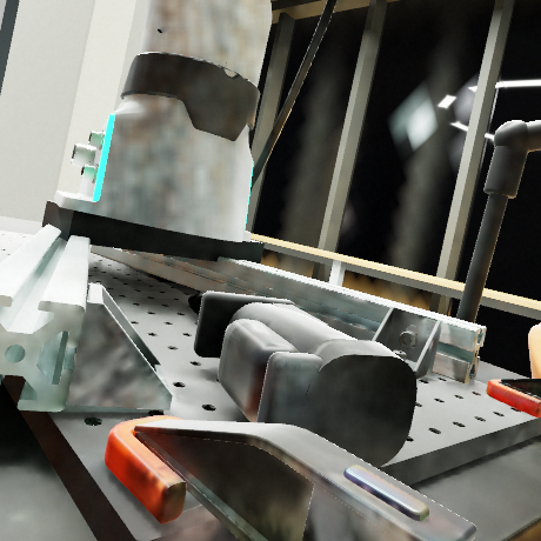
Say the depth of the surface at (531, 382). 12.6 in
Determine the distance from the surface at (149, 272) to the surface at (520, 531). 16.8 in
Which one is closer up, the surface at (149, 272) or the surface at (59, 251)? The surface at (59, 251)
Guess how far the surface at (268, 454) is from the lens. 4.6 in
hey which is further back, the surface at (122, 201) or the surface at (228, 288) The surface at (228, 288)
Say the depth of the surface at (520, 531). 7.6 in
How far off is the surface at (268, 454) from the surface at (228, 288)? 14.1 in
